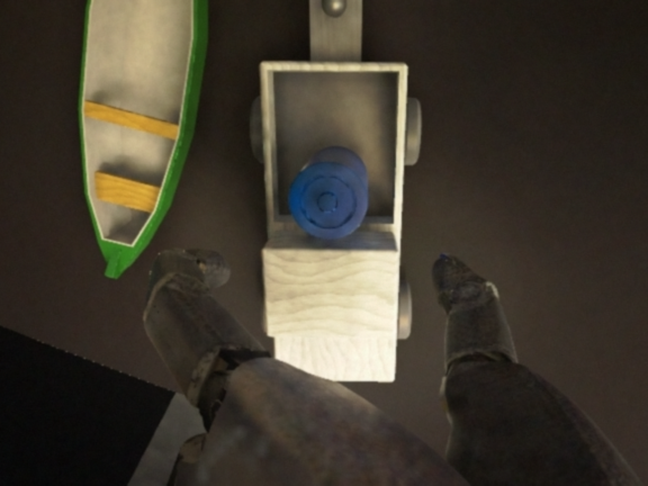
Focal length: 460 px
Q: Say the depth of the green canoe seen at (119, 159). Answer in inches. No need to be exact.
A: 11 inches
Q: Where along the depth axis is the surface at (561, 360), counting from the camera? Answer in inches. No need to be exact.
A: 12 inches
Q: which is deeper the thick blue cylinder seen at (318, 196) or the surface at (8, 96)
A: the surface at (8, 96)
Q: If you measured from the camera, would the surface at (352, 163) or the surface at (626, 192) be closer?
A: the surface at (352, 163)
